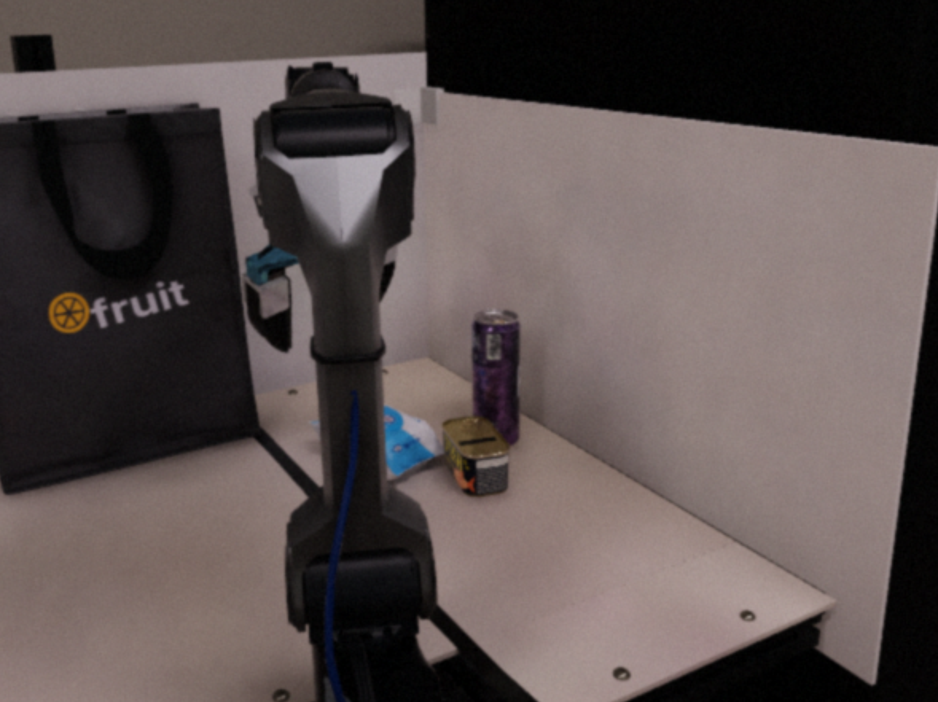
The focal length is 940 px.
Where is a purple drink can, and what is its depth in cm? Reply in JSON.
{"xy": [496, 346], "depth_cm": 107.0}
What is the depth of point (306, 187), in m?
0.558
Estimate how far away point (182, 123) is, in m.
1.034
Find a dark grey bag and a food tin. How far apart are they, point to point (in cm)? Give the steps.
Dark grey bag: pixel (131, 311), depth: about 106.6 cm
Food tin: pixel (469, 438), depth: about 103.0 cm
Gap in the image plane: about 40.4 cm
Depth gap = 106.6 - 103.0 = 3.6 cm
Distance = sqrt(gap in the image plane^2 + depth gap^2) = sqrt(40.4^2 + 3.6^2) = 40.6 cm
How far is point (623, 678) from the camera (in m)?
0.721
